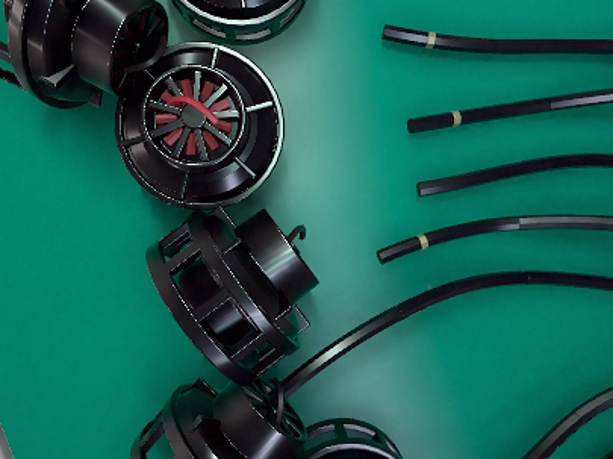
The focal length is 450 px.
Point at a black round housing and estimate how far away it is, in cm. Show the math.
Location: (223, 147)
Opposite edges: (142, 187), (261, 68)
Size in pixels = sqrt((261 - 142)**2 + (187 - 68)**2) = 168 px
Actual size ~ 3.9 cm
Depth = focal length * actual size / size in pixels = 450 * 3.9 / 168 = 10.4 cm
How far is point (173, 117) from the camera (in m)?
0.093
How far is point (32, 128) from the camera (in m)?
0.115
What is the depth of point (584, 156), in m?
0.126
